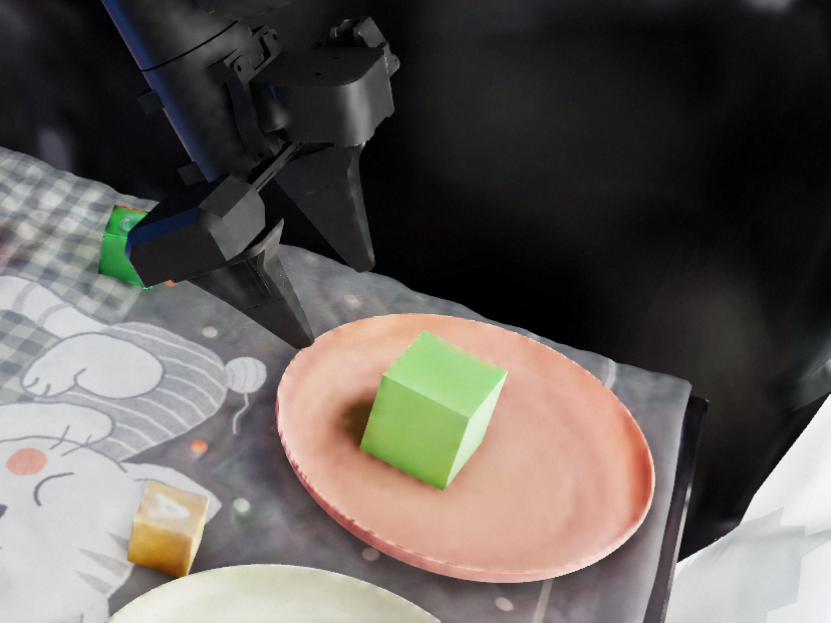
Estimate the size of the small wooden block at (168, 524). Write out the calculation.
Real span ≈ 3.8 cm
Edge pixels: (155, 568), (179, 488)
Apparent span = sqrt((179 - 155)^2 + (568 - 488)^2) = 84 px
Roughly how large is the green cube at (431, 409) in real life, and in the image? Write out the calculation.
Real span ≈ 7.0 cm
Edge pixels: (402, 469), (461, 348)
Apparent span = sqrt((461 - 402)^2 + (469 - 348)^2) = 135 px
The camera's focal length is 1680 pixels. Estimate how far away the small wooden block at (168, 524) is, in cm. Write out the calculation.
Distance = focal length * real span / apparent span = 1680 * 3.8 / 84 = 76.0 cm
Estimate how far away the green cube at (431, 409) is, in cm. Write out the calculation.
Distance = focal length * real span / apparent span = 1680 * 7.0 / 135 = 87.1 cm
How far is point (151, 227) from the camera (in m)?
0.782
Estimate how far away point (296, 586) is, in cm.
76.3
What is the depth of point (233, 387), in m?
0.895
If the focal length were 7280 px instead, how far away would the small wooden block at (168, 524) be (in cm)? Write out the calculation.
Distance = focal length * real span / apparent span = 7280 * 3.8 / 84 = 329.3 cm
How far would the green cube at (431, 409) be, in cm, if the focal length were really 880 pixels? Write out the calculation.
Distance = focal length * real span / apparent span = 880 * 7.0 / 135 = 45.6 cm
